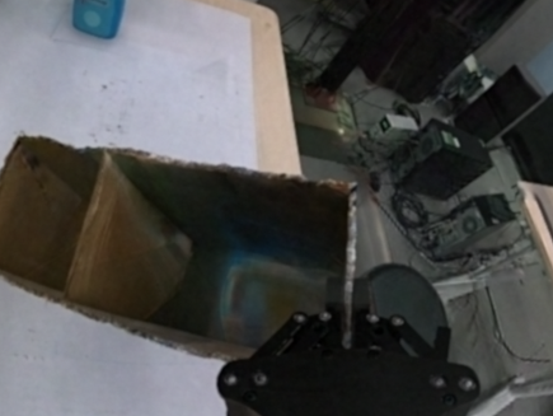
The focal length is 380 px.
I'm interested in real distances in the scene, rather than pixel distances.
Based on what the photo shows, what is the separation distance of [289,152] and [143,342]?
0.377 meters

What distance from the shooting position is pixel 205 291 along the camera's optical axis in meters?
0.340

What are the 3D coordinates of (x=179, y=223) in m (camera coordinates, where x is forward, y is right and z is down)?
(0.315, -0.082, 0.014)

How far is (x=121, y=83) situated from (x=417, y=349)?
53.5 cm

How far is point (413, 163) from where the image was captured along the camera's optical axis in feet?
5.337

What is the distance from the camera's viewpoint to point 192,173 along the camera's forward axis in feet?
0.692

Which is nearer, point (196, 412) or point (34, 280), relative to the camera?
point (34, 280)

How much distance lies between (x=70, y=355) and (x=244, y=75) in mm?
520

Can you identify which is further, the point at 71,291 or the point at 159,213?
the point at 159,213

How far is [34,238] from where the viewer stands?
0.880ft

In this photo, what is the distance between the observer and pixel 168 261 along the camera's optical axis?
0.315 metres

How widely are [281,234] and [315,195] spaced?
88mm

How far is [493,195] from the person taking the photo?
58.67 inches

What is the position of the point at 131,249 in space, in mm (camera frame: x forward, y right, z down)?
(254, -102, 32)

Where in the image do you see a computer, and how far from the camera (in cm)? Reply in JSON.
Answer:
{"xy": [436, 143], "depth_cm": 150.5}

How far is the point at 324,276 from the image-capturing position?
0.329m

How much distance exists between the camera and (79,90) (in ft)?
1.557

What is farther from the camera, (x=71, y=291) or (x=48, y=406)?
(x=48, y=406)
